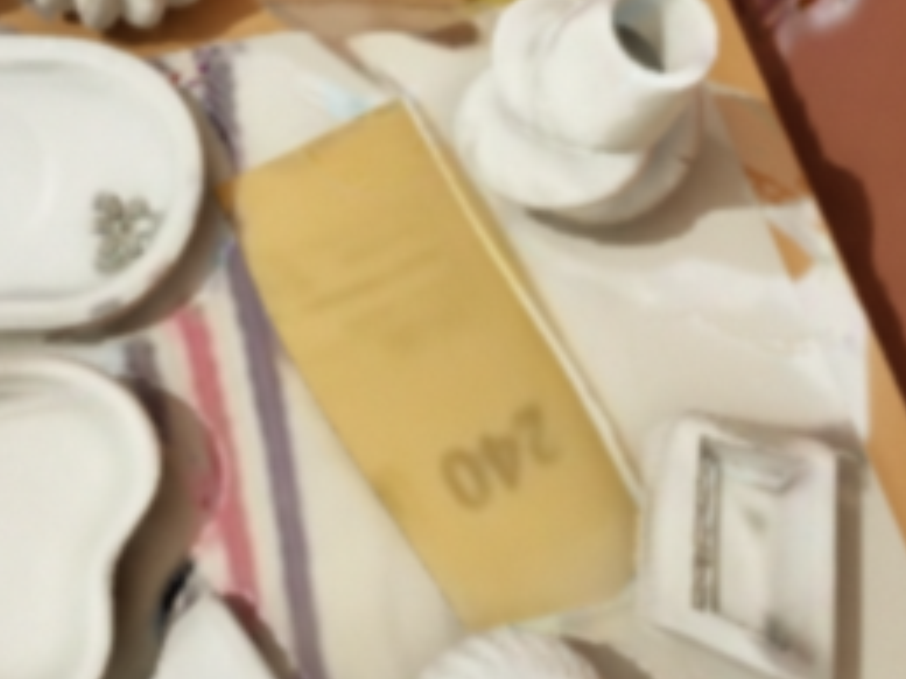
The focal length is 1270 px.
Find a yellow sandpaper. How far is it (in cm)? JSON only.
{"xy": [494, 533], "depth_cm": 29.9}
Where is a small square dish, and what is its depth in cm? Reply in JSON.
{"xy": [764, 582], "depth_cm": 30.7}
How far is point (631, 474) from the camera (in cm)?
31.6
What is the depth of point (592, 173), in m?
0.301
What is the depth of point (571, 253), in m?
0.332
